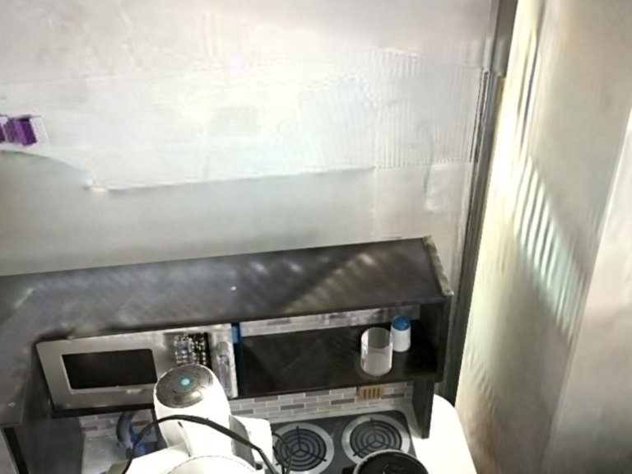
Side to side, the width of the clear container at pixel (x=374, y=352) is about 5 cm.
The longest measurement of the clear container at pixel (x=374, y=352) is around 7 cm.
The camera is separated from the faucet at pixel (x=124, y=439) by 134 cm.
